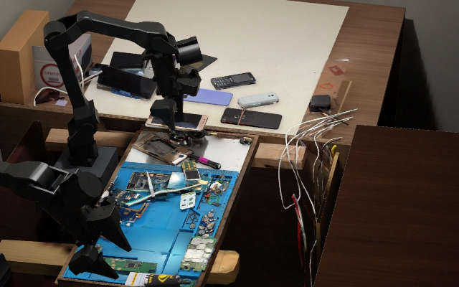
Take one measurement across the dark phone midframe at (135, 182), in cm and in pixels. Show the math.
Real size ≈ 5.1 cm
Opposite edges: (128, 182), (148, 182)
Size in pixels = 148 − 128 = 20 px
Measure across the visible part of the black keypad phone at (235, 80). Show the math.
Real size ≈ 12.6 cm
Opposite edges: (212, 84), (254, 77)
Size in pixels = √((254 − 212)² + (84 − 77)²) = 43 px
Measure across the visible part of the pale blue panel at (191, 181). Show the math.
Real size ≈ 10.5 cm
Opposite edges: (170, 179), (210, 183)
Size in pixels = √((210 − 170)² + (183 − 179)²) = 40 px
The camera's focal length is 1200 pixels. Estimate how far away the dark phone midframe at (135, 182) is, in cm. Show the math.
Depth = focal length × real size ÷ size in pixels = 1200 × 5.1 ÷ 20 = 306.0 cm
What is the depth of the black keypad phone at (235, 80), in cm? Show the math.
Depth = focal length × real size ÷ size in pixels = 1200 × 12.6 ÷ 43 = 351.6 cm
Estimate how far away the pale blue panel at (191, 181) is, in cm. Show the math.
Depth = focal length × real size ÷ size in pixels = 1200 × 10.5 ÷ 40 = 315.0 cm
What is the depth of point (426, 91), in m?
4.11
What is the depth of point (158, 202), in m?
3.00
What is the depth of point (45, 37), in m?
2.94
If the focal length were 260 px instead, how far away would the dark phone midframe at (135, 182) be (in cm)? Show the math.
Depth = focal length × real size ÷ size in pixels = 260 × 5.1 ÷ 20 = 66.3 cm
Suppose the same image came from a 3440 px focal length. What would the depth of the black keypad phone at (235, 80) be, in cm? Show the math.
Depth = focal length × real size ÷ size in pixels = 3440 × 12.6 ÷ 43 = 1008.0 cm
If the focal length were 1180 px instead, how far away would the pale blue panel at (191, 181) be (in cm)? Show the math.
Depth = focal length × real size ÷ size in pixels = 1180 × 10.5 ÷ 40 = 309.8 cm
